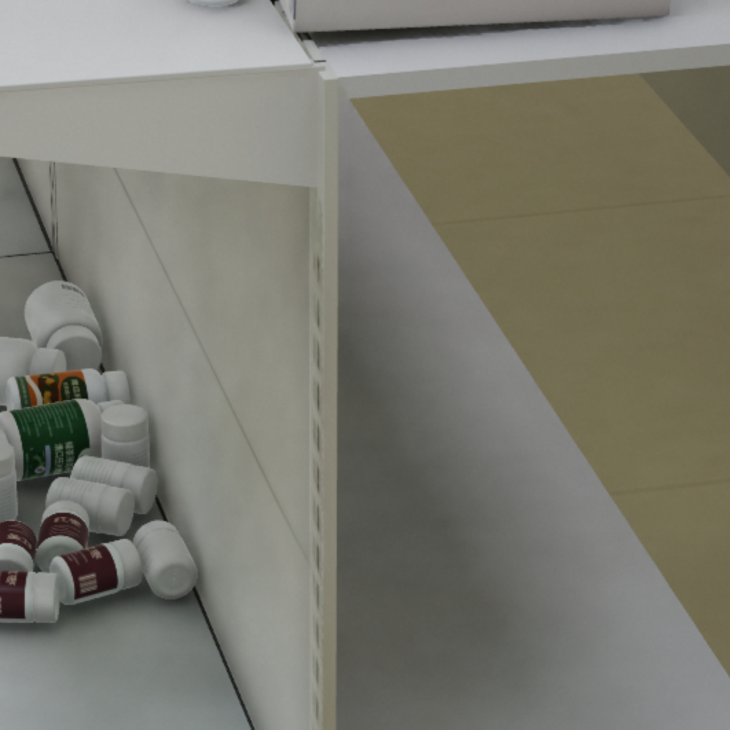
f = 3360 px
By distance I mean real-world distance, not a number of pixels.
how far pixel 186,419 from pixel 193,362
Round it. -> ~6 centimeters
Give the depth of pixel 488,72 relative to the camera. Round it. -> ~172 centimeters
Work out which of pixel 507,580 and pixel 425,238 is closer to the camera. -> pixel 507,580
